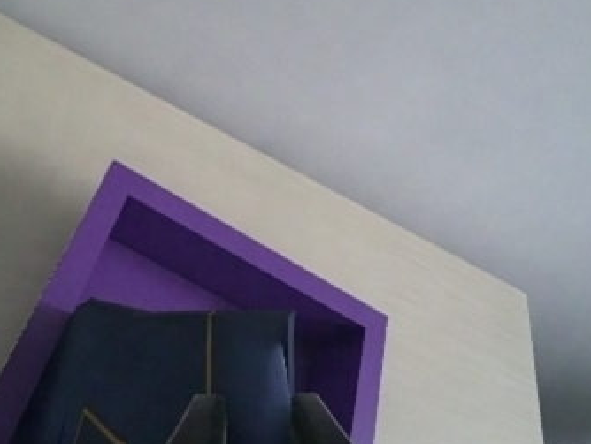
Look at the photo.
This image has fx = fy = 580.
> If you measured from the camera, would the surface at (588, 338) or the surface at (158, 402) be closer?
the surface at (158, 402)
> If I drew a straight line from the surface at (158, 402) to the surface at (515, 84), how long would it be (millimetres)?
approx. 454 mm
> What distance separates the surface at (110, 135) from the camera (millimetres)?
approx. 530 mm
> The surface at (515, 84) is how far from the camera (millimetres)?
approx. 524 mm
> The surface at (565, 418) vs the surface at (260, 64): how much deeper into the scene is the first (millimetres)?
approx. 628 mm
